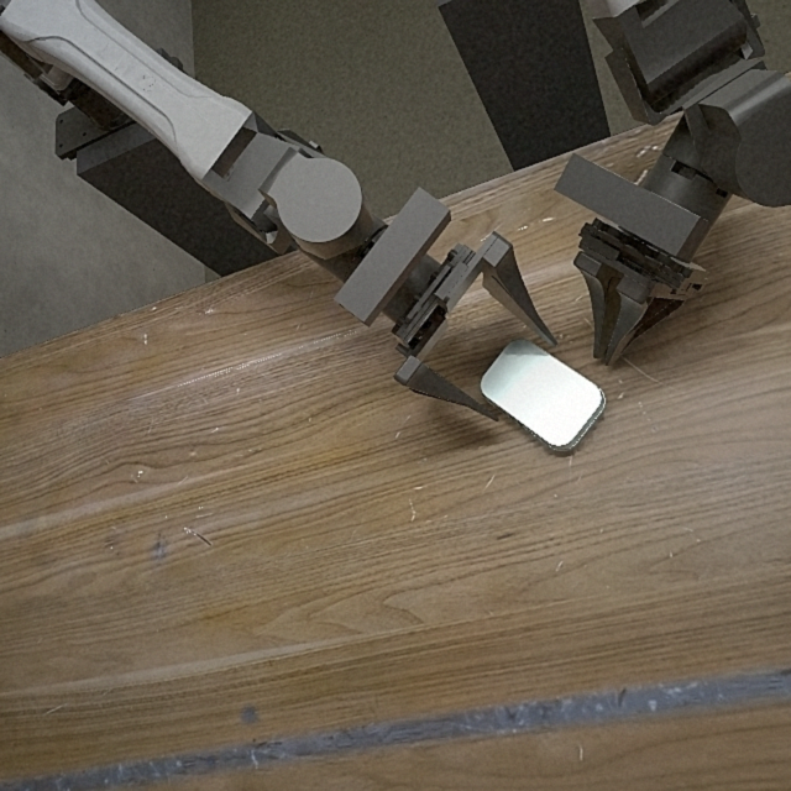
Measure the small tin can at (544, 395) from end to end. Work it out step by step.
True size: about 9.8 cm
Edges: (495, 359), (590, 429)
Size in pixels = sqrt((590 - 495)^2 + (429 - 359)^2) = 118 px
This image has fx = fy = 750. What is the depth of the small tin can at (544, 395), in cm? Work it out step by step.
Distance = focal length * true size / size in pixels = 750 * 9.8 / 118 = 62.3 cm
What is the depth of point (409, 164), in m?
1.84
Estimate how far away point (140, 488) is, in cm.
77.4
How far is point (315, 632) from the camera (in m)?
0.65
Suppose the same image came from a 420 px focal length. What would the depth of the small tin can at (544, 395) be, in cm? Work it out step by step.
Distance = focal length * true size / size in pixels = 420 * 9.8 / 118 = 34.9 cm
